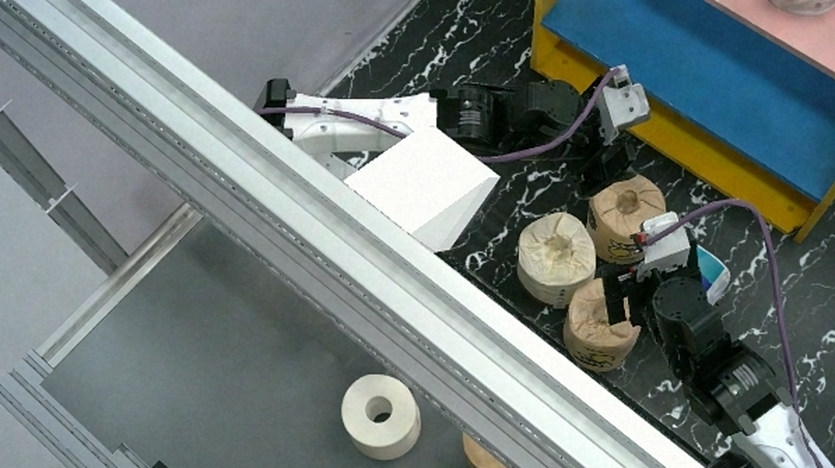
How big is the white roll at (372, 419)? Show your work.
Physical size ≈ 10.0 cm
Edges: (348, 432), (413, 400)
Size in the image = √((413 - 348)² + (432 - 400)²) = 72 px
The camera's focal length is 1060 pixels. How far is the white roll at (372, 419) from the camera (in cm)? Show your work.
Depth = focal length × physical size / size in the image = 1060 × 10.0 / 72 = 147.2 cm
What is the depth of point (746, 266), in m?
1.61
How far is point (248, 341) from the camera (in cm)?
161.5
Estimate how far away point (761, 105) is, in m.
1.53
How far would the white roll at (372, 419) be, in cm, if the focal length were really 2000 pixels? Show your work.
Depth = focal length × physical size / size in the image = 2000 × 10.0 / 72 = 277.8 cm
